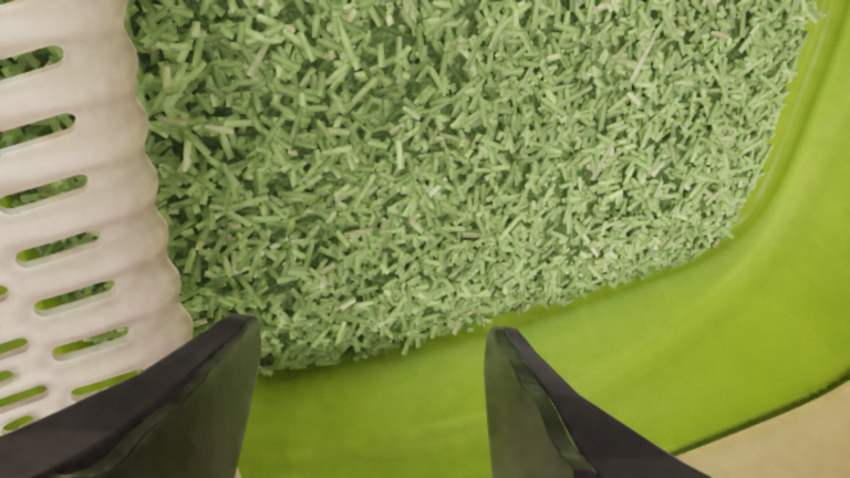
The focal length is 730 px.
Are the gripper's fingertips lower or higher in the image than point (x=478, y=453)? higher
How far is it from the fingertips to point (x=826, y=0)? 26.1 cm
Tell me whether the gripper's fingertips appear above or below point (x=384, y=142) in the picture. below
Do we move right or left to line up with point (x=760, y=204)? right
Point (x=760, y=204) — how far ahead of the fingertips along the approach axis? 15.8 cm
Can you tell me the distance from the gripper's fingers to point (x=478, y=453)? 14.8 cm
